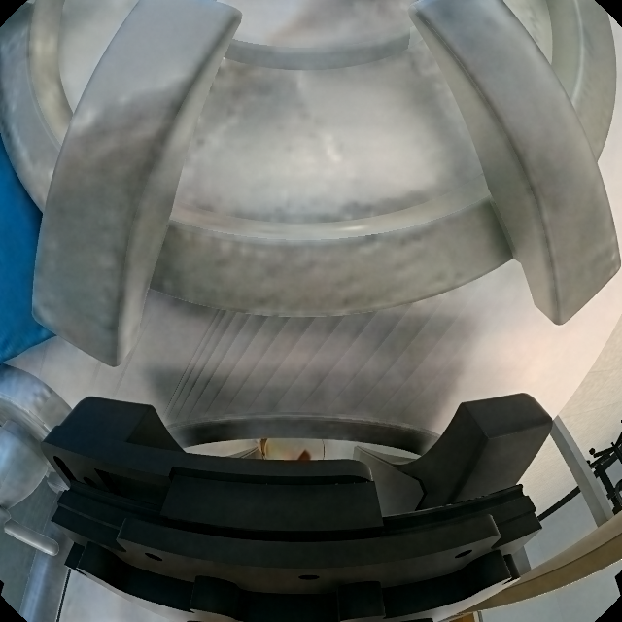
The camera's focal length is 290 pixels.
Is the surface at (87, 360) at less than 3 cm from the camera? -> No
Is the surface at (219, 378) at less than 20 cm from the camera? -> Yes
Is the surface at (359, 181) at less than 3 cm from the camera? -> No
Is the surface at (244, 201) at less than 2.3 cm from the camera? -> No
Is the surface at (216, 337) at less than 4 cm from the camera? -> No
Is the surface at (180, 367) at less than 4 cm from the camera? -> No
